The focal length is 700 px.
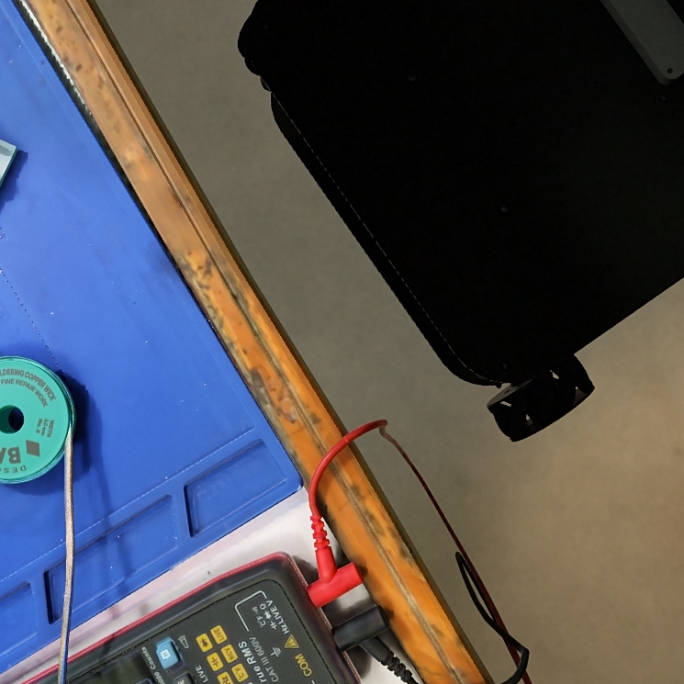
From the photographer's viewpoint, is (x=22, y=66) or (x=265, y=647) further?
(x=22, y=66)

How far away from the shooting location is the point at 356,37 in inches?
32.59

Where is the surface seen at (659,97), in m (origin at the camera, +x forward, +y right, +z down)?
(0.804, 0.369, -0.283)

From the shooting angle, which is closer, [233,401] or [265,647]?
[265,647]

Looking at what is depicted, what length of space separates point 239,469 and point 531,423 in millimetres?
803

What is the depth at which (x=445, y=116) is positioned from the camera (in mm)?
814

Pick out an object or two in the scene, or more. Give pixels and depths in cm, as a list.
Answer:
- black multimeter probe cable [522,651]: 28.5 cm
- black probe plug [366,630]: 26.0 cm
- red probe plug [346,580]: 26.3 cm
- teal desoldering braid spool [23,386]: 27.7 cm
- red multimeter probe cable [360,432]: 27.5 cm

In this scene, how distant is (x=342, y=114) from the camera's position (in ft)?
2.69

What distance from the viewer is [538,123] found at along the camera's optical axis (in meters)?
0.81

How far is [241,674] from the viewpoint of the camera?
258 mm

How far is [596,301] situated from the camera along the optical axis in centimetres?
78.6

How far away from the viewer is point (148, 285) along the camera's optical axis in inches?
11.29

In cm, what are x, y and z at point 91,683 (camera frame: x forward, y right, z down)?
(26.3, -9.5, 12.9)

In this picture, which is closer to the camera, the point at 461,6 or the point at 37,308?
the point at 37,308

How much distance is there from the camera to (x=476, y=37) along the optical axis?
32.26 inches

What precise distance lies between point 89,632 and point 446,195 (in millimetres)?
639

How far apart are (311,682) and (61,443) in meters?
0.13

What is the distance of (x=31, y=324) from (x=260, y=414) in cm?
10.0
